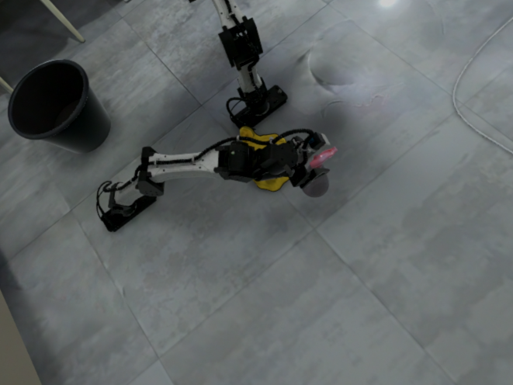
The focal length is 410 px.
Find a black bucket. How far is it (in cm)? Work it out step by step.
Location: (56, 102)
Edge pixels: (51, 144), (75, 62)
Size in pixels = sqrt((75 - 51)**2 + (144 - 62)**2) = 85 px
Real size ~ 28.8 cm
Distance from the camera = focal length * real size / size in pixels = 410 * 28.8 / 85 = 138.9 cm
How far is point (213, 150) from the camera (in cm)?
94.1
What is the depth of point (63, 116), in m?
1.562
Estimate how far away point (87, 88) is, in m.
1.321
